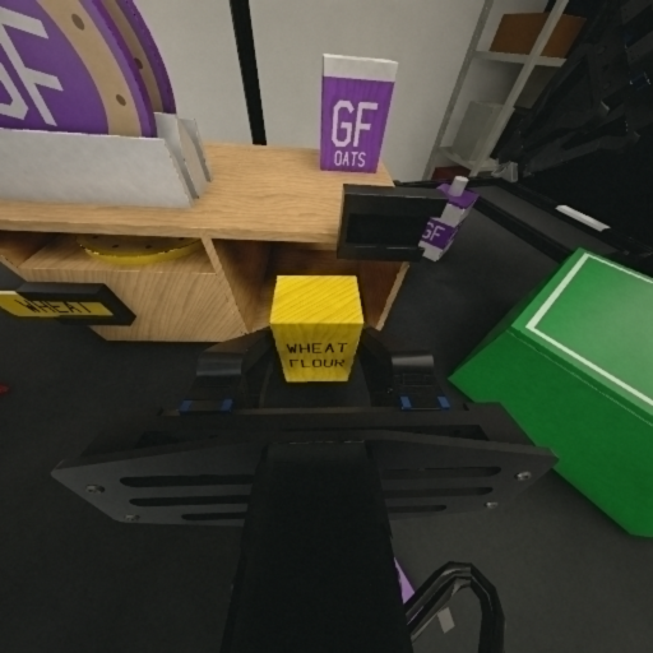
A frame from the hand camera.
Say which is nearer to the lens: point (520, 398) or point (310, 51).
Answer: point (520, 398)
the depth at the wheat card at (36, 306)? Round it.
Answer: 17 cm or so.
I'd like to know how much farther the purple white carton at (466, 200) is than the purple box at (355, 111) from where the camera is. Round it.
Answer: Around 11 cm, I think.
In this image, is point (535, 417) over 7.6 cm away from the camera?
Answer: yes
